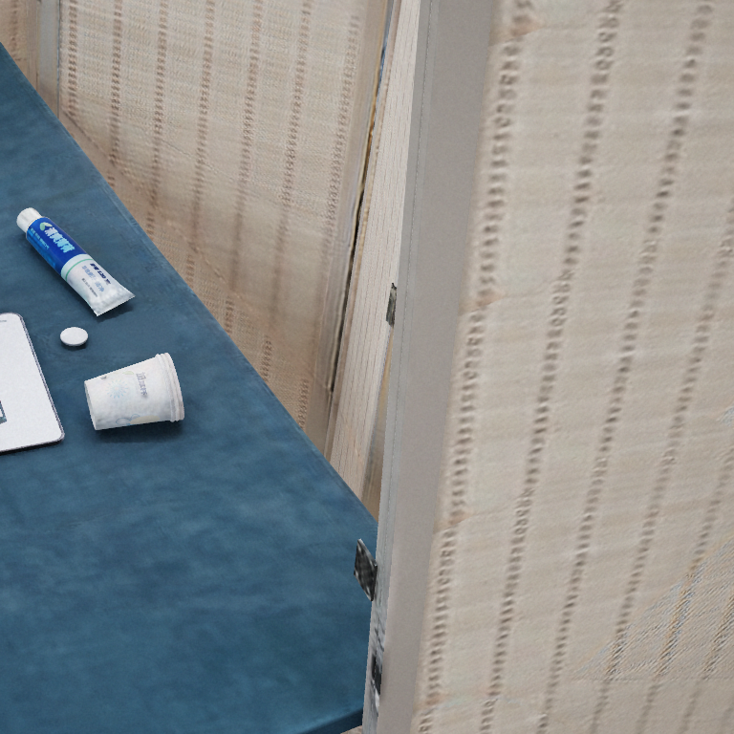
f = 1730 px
farther item, the white paper cup at pixel [148, 392] vs the point at [626, 388]: white paper cup at pixel [148, 392]
the point at [18, 413] camera depth (metres): 1.8
depth diff the point at [257, 37] - the point at [670, 555] (metres): 0.6
the point at [581, 349] camera distance (metres): 1.4
sensor-to-point at [537, 25] distance (metres): 1.1
d(the white paper cup at pixel [148, 392], the point at [257, 37]) (metres): 0.6
the point at [562, 401] camera range (metres): 1.4
